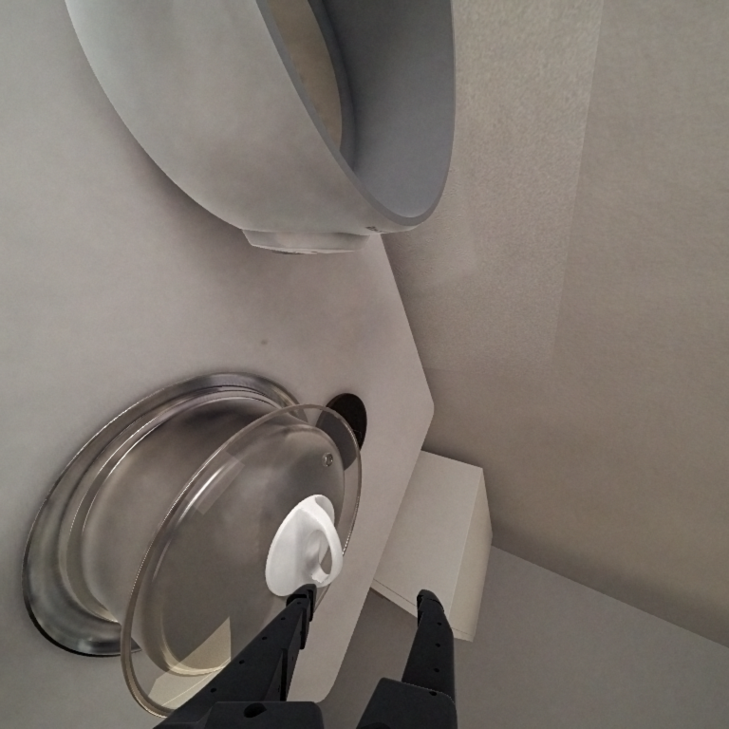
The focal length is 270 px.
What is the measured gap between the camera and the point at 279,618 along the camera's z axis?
0.328 ft

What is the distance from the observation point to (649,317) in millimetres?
366

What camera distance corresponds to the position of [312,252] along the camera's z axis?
0.655ft

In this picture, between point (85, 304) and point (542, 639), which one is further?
point (542, 639)

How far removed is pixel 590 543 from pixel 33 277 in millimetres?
1495

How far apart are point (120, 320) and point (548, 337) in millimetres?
552

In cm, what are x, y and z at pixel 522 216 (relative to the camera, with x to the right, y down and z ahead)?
(20.3, -18.9, 34.4)

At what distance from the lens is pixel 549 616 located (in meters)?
1.37

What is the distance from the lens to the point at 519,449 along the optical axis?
745 mm

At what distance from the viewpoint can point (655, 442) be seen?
20.47 inches

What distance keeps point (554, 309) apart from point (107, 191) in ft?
1.71

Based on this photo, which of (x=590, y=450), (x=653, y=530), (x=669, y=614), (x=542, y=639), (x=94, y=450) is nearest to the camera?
(x=94, y=450)

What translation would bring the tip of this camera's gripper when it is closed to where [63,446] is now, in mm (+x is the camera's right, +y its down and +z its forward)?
(-184, -52, 47)

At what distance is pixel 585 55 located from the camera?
0.24 meters

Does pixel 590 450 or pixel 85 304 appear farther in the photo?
pixel 590 450

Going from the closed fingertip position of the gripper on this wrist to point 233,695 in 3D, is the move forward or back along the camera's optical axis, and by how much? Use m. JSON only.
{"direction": "back", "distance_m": 0.053}

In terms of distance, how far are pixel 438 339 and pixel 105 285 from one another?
514 millimetres

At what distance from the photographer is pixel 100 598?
16.9 centimetres

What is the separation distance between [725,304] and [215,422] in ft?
1.86

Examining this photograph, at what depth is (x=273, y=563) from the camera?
0.17m

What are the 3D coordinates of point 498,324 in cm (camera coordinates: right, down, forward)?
(24.0, -7.2, 47.9)

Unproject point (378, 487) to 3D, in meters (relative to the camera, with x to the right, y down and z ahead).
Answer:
(0.027, 0.245, 0.535)

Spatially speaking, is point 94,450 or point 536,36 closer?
point 94,450

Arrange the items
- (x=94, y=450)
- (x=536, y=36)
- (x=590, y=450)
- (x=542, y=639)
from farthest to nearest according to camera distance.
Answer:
(x=542, y=639) → (x=590, y=450) → (x=536, y=36) → (x=94, y=450)

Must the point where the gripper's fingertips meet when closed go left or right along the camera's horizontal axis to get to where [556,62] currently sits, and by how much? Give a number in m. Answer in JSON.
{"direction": "right", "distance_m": 0.184}

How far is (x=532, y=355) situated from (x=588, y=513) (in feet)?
2.29

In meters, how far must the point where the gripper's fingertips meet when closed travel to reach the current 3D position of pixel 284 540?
0.07
